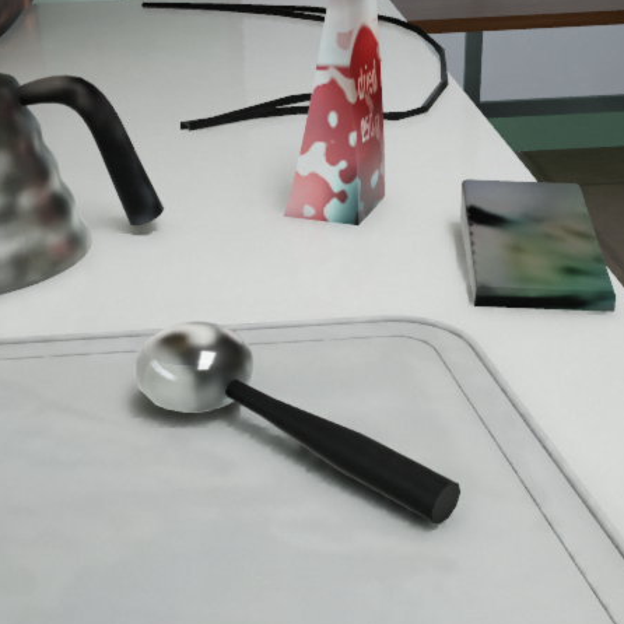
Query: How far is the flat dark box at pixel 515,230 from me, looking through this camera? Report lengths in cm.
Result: About 63.0 centimeters
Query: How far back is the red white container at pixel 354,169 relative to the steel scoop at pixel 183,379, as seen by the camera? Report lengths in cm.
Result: About 23.2 centimeters
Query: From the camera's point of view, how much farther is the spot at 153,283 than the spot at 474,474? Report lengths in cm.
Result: About 19.7 centimeters
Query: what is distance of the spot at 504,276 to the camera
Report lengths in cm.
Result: About 58.9 centimeters
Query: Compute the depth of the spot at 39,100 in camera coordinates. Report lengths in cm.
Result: About 64.3 centimeters
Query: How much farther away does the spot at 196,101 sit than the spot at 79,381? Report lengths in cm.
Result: About 52.7 centimeters
